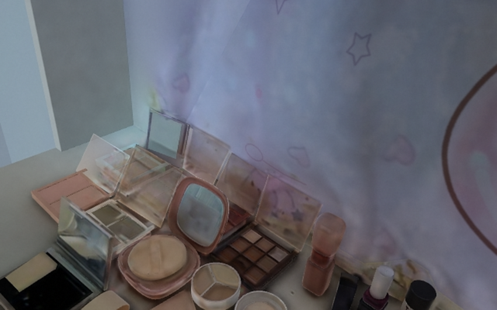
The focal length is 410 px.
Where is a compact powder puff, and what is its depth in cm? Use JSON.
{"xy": [172, 255], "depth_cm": 40.1}
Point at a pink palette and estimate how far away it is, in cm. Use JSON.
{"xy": [106, 173], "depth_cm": 49.5}
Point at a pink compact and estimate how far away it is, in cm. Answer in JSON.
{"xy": [194, 194], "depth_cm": 43.4}
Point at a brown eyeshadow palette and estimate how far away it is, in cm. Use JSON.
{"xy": [245, 251], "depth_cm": 42.6}
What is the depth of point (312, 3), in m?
0.290
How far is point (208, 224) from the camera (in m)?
0.421
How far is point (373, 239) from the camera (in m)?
0.393
